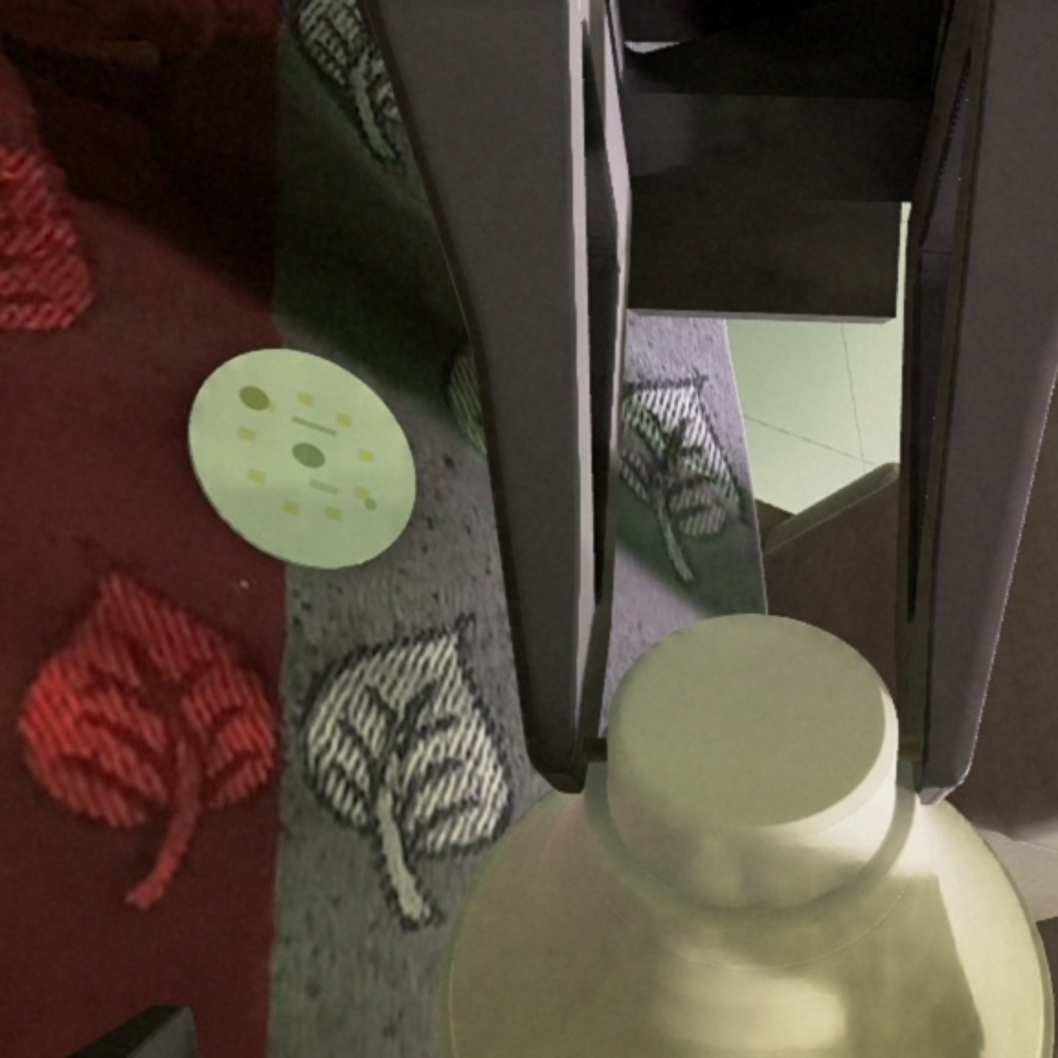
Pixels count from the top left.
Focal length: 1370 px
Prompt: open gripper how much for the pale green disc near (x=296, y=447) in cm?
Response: 5.5

